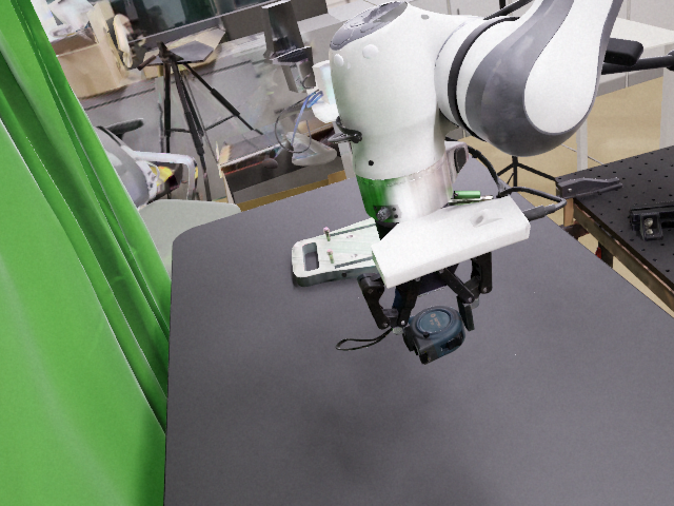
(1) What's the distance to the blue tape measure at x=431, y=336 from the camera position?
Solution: 64.9cm
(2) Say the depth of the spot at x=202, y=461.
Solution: 76.2cm
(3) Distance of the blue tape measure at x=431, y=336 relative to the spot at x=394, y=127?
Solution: 25.0cm
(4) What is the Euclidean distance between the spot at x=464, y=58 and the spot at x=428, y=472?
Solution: 44.6cm
